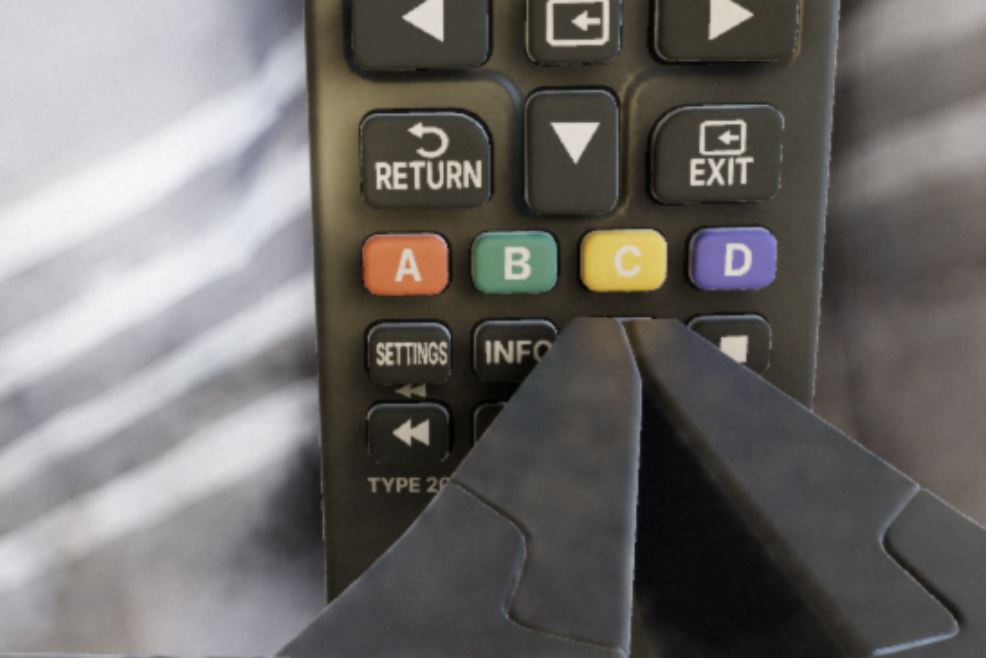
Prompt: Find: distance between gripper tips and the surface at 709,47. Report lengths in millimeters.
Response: The surface at 709,47 is 28 millimeters away.

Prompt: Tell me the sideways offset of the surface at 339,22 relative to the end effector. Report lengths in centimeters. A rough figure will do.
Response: From here, 2 centimeters left.

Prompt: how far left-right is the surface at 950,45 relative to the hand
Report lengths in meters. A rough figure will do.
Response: 0.03 meters right.

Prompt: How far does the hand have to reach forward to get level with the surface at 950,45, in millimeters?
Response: 12 millimeters.

